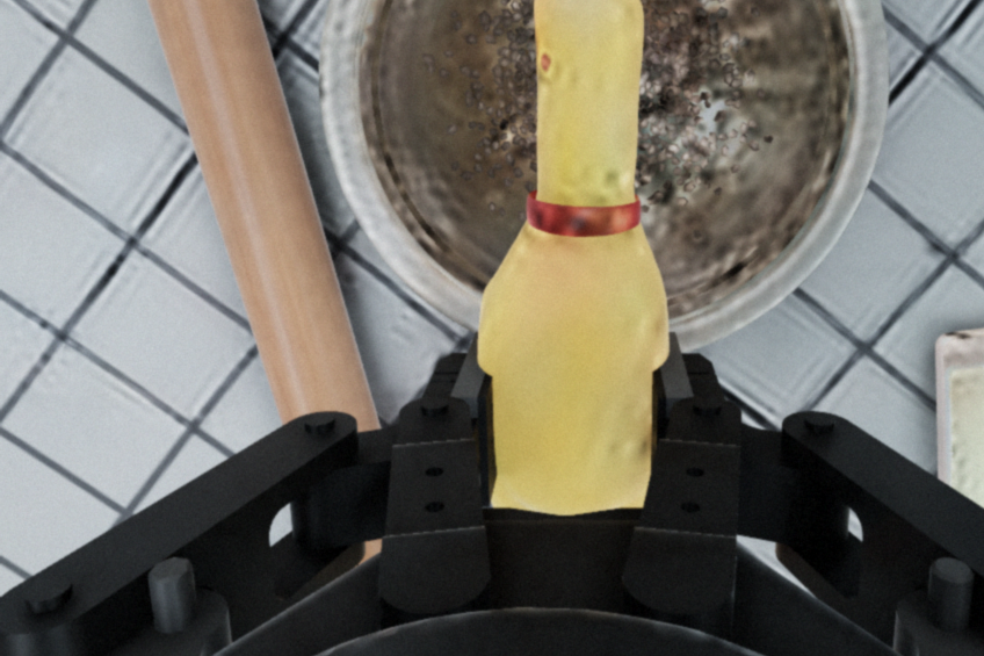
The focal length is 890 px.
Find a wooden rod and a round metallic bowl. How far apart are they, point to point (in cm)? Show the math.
Wooden rod: pixel (257, 125), depth ~ 23.1 cm
Round metallic bowl: pixel (818, 81), depth ~ 22.3 cm
Gap across the image ~ 14.5 cm
Depth gap = 23.1 - 22.3 = 0.8 cm
Distance = sqrt(gap across the image**2 + depth gap**2) = sqrt(14.5**2 + 0.8**2) = 14.5 cm
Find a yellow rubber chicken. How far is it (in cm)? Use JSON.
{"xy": [559, 454], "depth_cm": 16.6}
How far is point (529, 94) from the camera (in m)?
0.24
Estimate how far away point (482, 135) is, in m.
0.24
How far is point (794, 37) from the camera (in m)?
0.23
